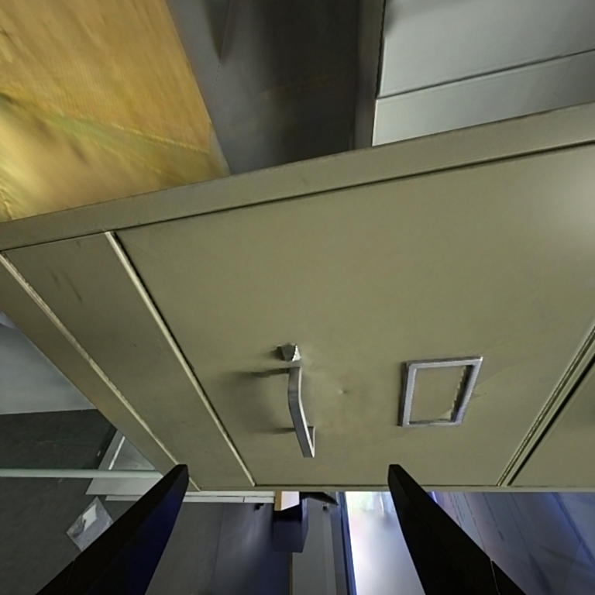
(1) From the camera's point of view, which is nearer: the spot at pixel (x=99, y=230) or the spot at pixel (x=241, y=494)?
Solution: the spot at pixel (x=99, y=230)
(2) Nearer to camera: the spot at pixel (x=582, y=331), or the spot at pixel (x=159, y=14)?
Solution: the spot at pixel (x=582, y=331)
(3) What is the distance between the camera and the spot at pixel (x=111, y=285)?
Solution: about 14.8 cm
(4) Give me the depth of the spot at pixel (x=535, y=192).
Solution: about 10.7 cm
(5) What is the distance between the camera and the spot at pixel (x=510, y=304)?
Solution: about 13.8 cm
